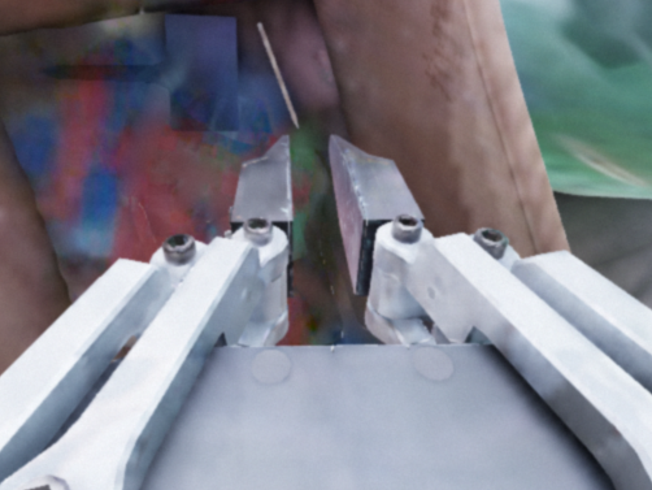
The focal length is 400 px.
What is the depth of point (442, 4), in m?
0.119
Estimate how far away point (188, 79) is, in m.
0.222
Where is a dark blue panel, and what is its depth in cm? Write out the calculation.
Pixel: (201, 46)
Opposite edges: (41, 72), (237, 72)
Size in the image = 237 - 41 = 196 px
True size ~ 10.3 cm
Depth = focal length * true size / size in the image = 400 * 10.3 / 196 = 21.0 cm
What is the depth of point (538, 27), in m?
0.161
